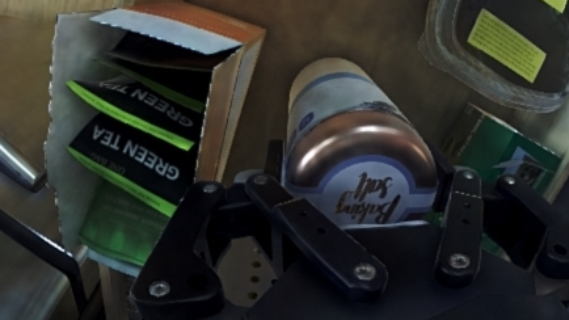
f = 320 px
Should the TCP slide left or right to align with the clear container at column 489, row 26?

right

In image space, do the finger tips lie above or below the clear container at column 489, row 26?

below

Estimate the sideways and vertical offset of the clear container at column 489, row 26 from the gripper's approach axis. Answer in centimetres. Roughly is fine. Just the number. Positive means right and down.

9, -7

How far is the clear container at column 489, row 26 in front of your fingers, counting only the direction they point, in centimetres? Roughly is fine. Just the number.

3

